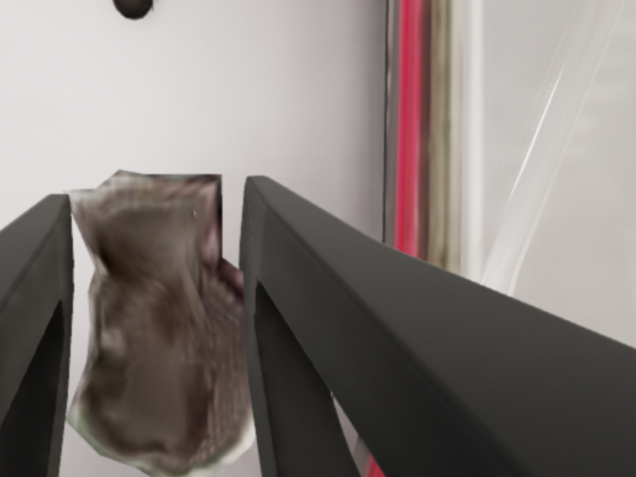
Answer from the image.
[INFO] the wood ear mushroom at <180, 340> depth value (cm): 9.9
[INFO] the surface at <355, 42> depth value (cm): 27.8
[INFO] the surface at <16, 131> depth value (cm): 25.1
